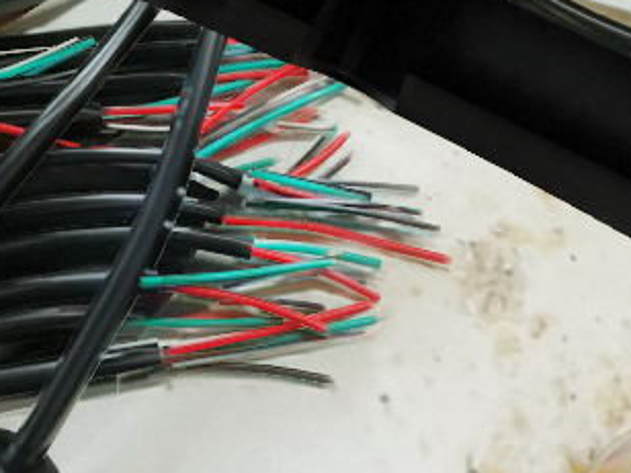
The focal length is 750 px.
Q: The spot at x=533, y=109 and the spot at x=25, y=72: which one is nearer to the camera?
A: spot at x=533, y=109
Q: Estimate the camera's range to the spot at x=91, y=158. In centimeters, please. Digits only.
A: 20.2
Q: How far into the scene is the spot at x=394, y=244, counting from the camera? In centimeters, please. Digits only.
A: 22.0
Q: What's the depth of the spot at x=125, y=361 in this frame? In centimeters, please. Digits only.
A: 19.6
Q: Taking 30 centimetres as the threshold, is the spot at x=101, y=142 beyond it from the camera? Reply YES or NO.
A: NO.
Q: Say the depth of the spot at x=3, y=39. In centimeters, please. Digits only.
A: 22.5
